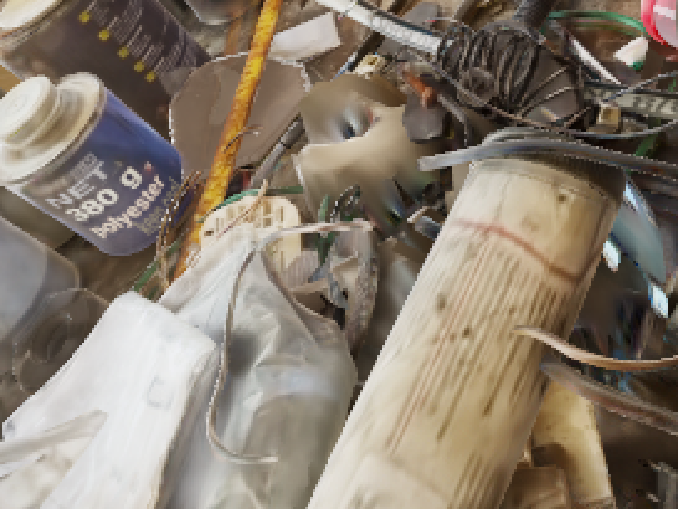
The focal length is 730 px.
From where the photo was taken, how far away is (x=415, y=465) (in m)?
0.22

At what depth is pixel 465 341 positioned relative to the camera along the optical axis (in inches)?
8.81

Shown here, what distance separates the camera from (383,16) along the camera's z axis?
0.41 metres

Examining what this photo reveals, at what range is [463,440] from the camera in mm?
221

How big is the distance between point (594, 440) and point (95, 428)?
6.91 inches

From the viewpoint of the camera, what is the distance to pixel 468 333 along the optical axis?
0.735ft

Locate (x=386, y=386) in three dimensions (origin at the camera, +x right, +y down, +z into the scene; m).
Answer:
(0.016, 0.041, 0.233)

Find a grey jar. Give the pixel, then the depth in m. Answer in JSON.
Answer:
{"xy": [18, 281], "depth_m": 0.480}

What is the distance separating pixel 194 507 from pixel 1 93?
1.118 ft

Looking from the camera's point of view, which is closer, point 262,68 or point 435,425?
point 435,425

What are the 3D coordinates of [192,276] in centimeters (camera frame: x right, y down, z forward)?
(-7.3, 1.0, 39.3)

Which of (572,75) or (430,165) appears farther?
(572,75)

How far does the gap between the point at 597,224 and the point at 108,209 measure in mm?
336

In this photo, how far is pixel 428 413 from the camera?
223 mm

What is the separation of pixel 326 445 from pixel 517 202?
0.369 ft

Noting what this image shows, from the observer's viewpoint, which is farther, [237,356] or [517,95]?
[517,95]

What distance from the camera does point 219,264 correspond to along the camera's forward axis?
0.38 m

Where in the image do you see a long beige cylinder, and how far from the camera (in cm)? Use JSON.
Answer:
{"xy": [425, 450], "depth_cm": 22.2}

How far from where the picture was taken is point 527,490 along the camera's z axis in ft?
0.81

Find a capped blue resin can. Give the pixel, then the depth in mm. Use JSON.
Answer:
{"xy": [95, 162], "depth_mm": 458}
